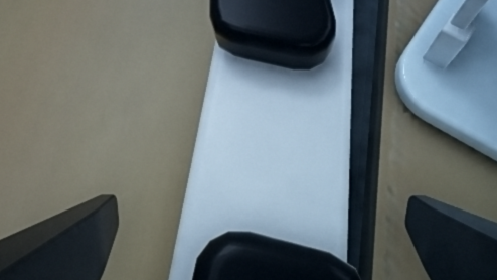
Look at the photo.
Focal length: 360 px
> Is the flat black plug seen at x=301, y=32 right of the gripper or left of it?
Hmm, right.
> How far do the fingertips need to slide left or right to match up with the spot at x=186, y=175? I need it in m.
It's 0.029 meters left.
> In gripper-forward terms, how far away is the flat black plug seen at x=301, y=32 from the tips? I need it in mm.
22 millimeters or so.
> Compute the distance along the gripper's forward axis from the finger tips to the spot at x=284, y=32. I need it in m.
Approx. 0.023 meters.
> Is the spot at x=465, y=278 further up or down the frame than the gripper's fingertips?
The spot at x=465, y=278 is further down in the frame.
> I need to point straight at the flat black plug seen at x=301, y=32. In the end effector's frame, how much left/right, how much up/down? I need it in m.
Move the gripper 0.013 meters right and 0.051 meters up.
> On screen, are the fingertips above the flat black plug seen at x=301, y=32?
No.
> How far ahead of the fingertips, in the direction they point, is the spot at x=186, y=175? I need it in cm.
4.4 centimeters in the pointing direction.
